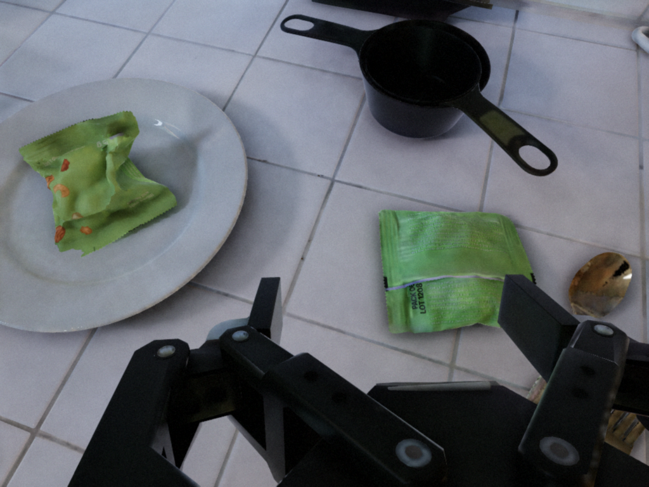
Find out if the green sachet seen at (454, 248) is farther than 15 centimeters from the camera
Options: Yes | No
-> Yes
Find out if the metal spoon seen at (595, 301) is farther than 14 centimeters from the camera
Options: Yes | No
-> Yes
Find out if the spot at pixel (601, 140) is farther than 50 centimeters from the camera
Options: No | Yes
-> No
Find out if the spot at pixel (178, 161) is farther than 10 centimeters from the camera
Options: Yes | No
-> Yes
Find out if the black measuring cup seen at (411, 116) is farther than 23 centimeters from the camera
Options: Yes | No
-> Yes
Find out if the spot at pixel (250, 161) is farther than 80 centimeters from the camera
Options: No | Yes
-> No
